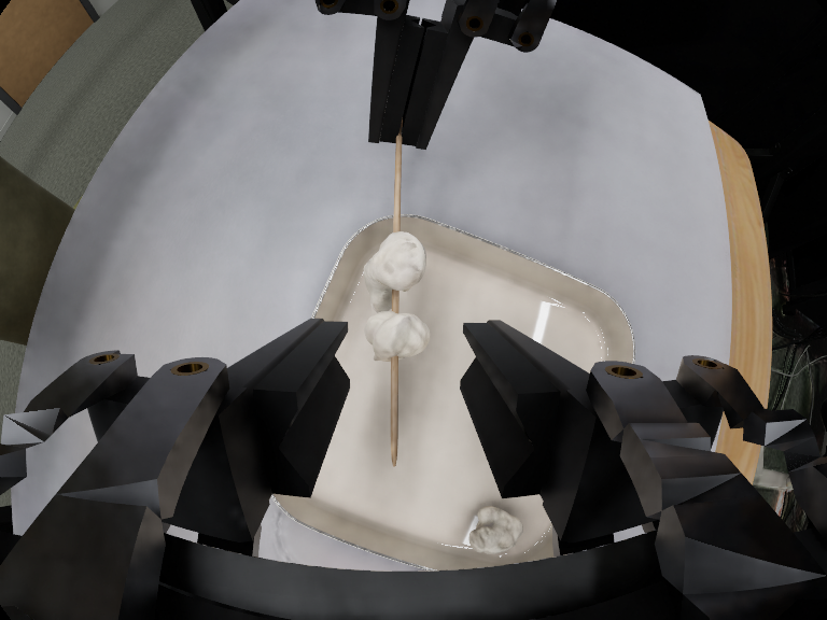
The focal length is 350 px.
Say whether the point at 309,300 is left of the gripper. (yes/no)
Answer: yes
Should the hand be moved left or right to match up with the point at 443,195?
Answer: right
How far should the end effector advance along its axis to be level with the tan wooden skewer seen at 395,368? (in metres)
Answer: around 0.008m
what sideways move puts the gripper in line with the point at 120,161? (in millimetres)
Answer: 223mm to the left
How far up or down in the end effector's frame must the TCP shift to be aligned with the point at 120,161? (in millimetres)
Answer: 113mm up
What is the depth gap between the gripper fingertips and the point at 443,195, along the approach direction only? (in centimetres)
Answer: around 8.9cm
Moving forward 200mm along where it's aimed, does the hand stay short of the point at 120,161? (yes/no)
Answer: no
